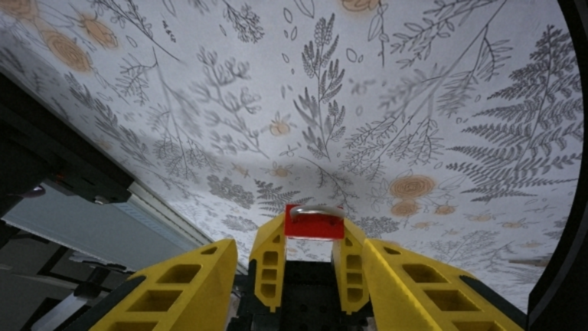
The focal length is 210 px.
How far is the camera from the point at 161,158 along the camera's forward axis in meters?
0.232

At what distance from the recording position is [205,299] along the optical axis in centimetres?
6.8

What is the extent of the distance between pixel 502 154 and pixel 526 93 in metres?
0.054

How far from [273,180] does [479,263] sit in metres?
0.337

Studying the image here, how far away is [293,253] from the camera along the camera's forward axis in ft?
1.316

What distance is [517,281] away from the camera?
0.343 metres

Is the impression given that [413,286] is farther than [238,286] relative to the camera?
No

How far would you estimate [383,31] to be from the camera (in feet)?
0.374

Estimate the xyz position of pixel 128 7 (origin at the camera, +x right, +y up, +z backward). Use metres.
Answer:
(-0.098, 0.093, -0.123)

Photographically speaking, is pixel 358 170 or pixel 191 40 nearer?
pixel 191 40

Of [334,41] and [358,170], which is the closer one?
[334,41]

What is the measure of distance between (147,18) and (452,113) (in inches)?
8.07

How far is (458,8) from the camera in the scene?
0.102m

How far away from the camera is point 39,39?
147mm

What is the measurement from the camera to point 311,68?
13.4 centimetres

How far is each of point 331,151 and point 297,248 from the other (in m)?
0.252

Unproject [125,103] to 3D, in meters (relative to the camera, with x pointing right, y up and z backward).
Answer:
(-0.144, 0.053, -0.179)
